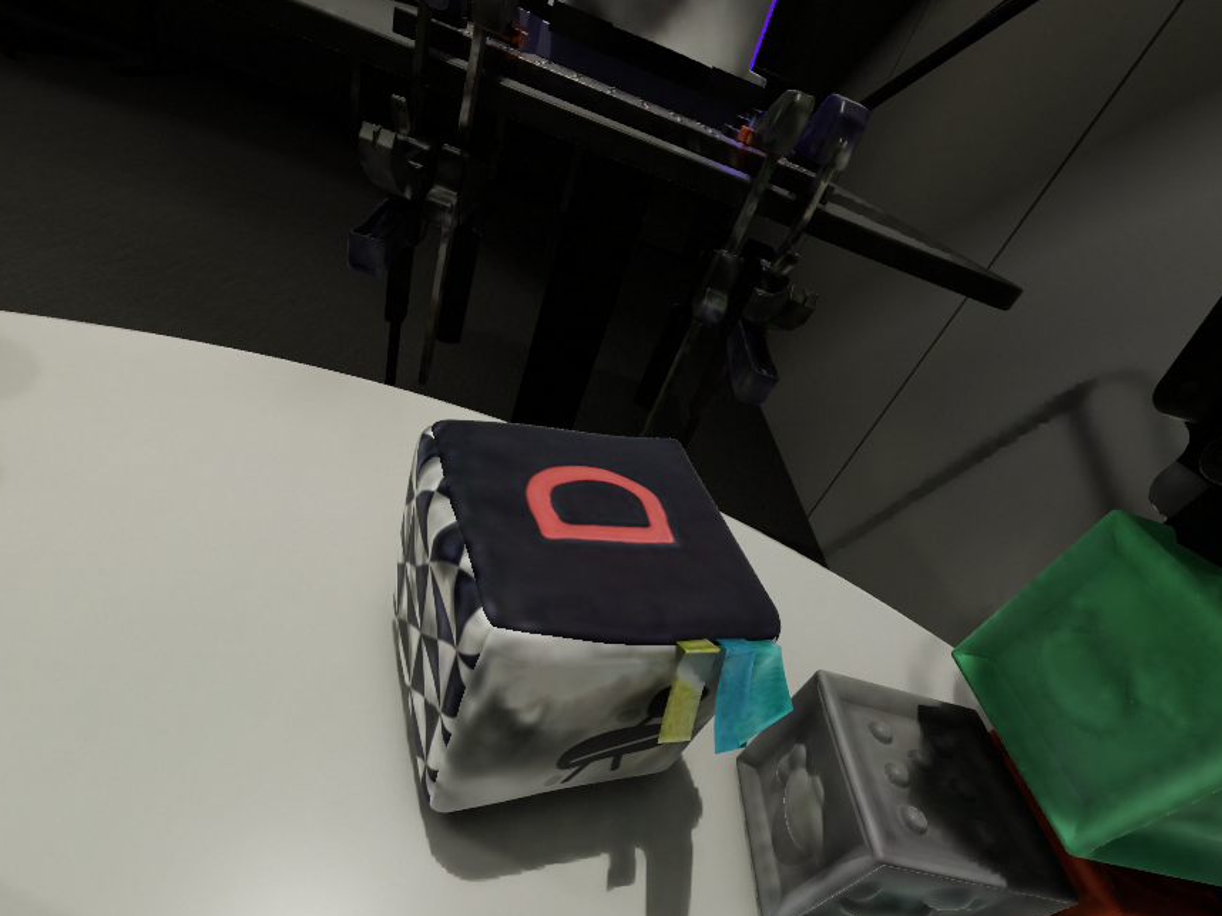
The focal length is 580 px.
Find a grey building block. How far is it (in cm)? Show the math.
Pixel: (836, 822)
Opposite edges: (753, 866), (1005, 763)
Apparent size = √((1005 - 753)² + (866 - 763)²) = 272 px
True size ≈ 7.7 cm
Distance = focal length × true size / apparent size = 580 × 7.7 / 272 = 16.4 cm
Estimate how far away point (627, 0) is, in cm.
41.5
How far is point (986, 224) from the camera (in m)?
1.42
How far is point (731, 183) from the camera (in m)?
0.36
